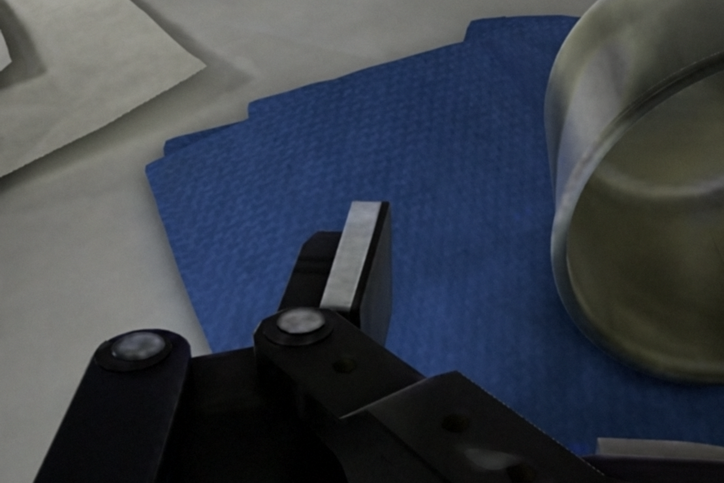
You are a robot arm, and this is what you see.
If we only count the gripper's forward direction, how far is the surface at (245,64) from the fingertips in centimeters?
15.4cm
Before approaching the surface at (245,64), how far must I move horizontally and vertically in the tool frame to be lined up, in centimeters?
left by 11.0cm, down by 1.4cm
